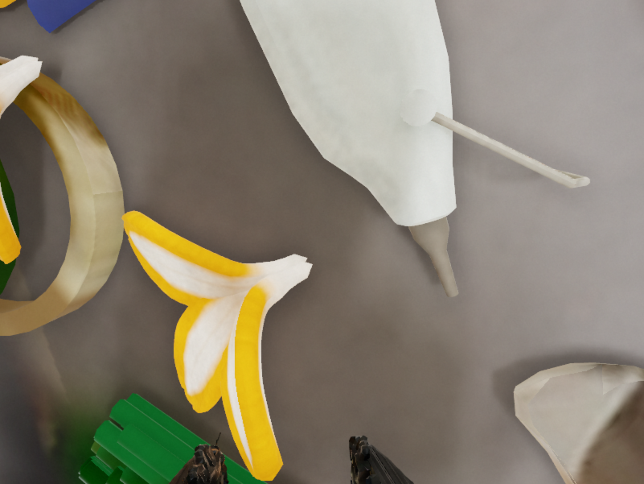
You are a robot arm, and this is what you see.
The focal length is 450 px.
Is the tape roll near (104, 196) beyond where the jaws end up after a 2 centimetres advance along their pointing direction?
[a] No
[b] Yes
Answer: b
right shift needed to reach the tape roll near (104, 196)?
[a] Yes
[b] No
Answer: b
alignment move for the white hot glue gun?
[a] left 2 centimetres and down 6 centimetres
[b] right 2 centimetres and down 6 centimetres
[c] left 2 centimetres and up 6 centimetres
[d] right 2 centimetres and up 6 centimetres
Answer: d
Report fingertip-to-point at (556, 373) range.
[a] 6 centimetres
[b] 1 centimetre
[c] 3 centimetres
Answer: a
How far ahead of your fingertips is the white hot glue gun, counting only the way the gripper faces? Roughly is fine.
Answer: 1 centimetre
Which way should you move, and how far in each direction, so you point directly at the point at (87, 135)?
[a] left 5 centimetres and up 6 centimetres
[b] right 5 centimetres and up 6 centimetres
[c] right 5 centimetres and down 6 centimetres
[d] left 5 centimetres and down 6 centimetres
Answer: a
In image space from the wrist cam, does the gripper go up or down toward the tape roll near (104, 196)?
[a] up
[b] down
Answer: a
